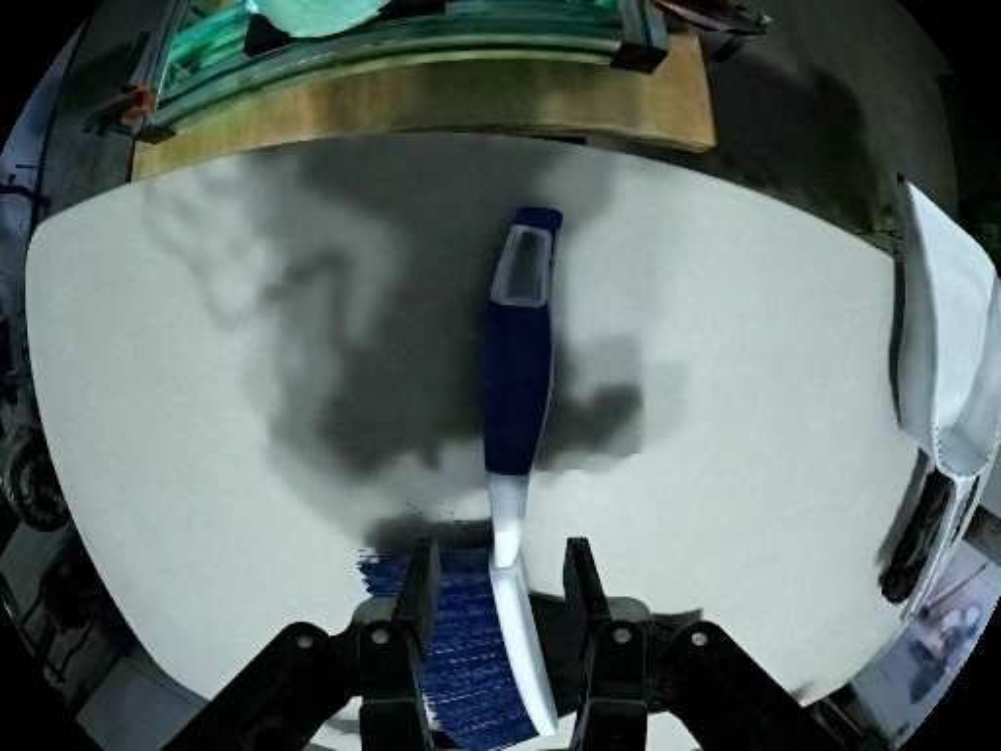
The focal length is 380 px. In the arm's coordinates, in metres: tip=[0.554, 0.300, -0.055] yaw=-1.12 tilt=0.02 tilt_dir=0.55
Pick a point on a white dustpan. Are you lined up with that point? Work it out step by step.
White dustpan: at (927, 370)
Where the gripper would land: (501, 518)
Error right in the image ≈ 0.251 m
Error up in the image ≈ 0.064 m
Image right, in the arm's axes = (cos(yaw), sin(yaw)) = (cos(-1.12), sin(-1.12)) = (0.436, -0.900)
Image up, in the arm's axes = (-sin(yaw), cos(yaw)) = (0.900, 0.436)
Move = error right × image right + error up × image up = 0.251 × (0.436, -0.900) + 0.064 × (0.900, 0.436) = (0.167, -0.198) m
Target = tip + move = (0.554, 0.300) + (0.167, -0.198) = (0.721, 0.102) m
Length of the move = √(0.167² + (-0.198)²) = 0.259 m
Lined up (within 0.02 m)? 0.259 ≥ 0.02, so no
